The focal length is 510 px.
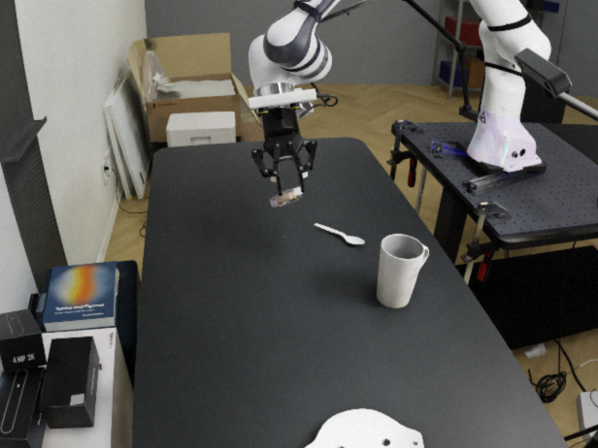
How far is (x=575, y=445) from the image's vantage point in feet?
4.954

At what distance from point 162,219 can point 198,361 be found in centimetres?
48.8

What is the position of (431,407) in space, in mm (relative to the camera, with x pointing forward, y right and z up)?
(791, 224, -303)

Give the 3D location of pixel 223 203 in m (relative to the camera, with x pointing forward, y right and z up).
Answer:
(1.320, -0.196, 0.055)

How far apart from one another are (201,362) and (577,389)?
159.2 cm

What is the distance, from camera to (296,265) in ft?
3.634

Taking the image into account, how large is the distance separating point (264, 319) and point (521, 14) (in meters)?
0.917

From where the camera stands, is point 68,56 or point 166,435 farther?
point 68,56

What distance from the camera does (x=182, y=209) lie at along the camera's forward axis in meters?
1.284

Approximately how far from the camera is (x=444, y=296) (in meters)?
1.036

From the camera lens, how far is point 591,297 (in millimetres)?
1808

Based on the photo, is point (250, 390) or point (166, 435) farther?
point (250, 390)

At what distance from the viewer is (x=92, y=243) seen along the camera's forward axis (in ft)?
7.126

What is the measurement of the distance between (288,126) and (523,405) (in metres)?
0.697

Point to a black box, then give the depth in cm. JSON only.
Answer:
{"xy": [66, 404], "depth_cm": 89.1}

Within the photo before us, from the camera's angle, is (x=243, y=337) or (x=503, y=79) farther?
(x=503, y=79)

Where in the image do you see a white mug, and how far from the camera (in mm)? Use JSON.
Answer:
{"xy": [399, 275], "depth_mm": 947}

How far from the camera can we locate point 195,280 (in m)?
1.047

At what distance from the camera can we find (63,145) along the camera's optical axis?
1.780m
